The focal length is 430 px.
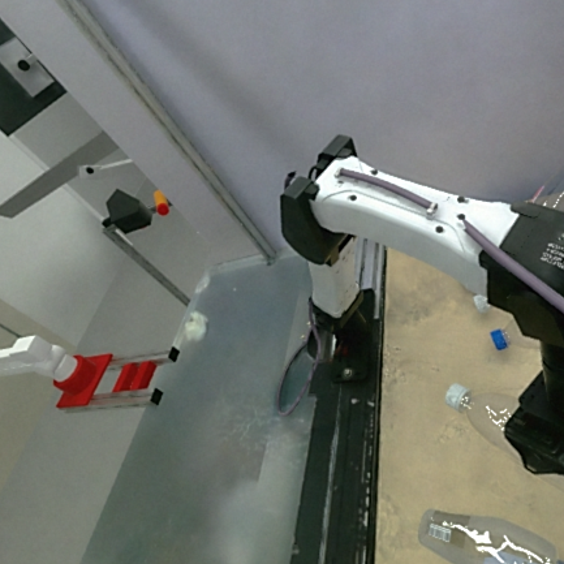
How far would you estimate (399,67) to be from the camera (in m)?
0.692

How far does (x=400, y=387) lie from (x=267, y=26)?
0.633 meters

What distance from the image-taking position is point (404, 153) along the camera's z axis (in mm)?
817

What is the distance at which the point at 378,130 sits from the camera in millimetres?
793

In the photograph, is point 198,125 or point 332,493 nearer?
point 332,493

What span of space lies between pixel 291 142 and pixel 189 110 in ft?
0.680

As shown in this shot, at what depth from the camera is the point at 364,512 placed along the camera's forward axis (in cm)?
61.8

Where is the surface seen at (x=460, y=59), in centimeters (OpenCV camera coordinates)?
(29.0, -36.2, 65.9)

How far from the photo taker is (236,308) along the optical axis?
105.3 cm

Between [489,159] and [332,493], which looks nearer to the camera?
[332,493]

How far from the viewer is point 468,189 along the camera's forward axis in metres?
0.849

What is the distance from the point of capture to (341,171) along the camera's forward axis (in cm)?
38.8

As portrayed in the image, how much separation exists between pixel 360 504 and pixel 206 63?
0.765 meters

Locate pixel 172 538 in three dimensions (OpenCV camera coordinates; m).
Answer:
(-0.177, 0.423, 0.756)

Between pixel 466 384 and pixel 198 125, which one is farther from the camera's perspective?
pixel 198 125

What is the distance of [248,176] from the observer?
0.951 m

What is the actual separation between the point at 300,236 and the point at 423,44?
0.435 m
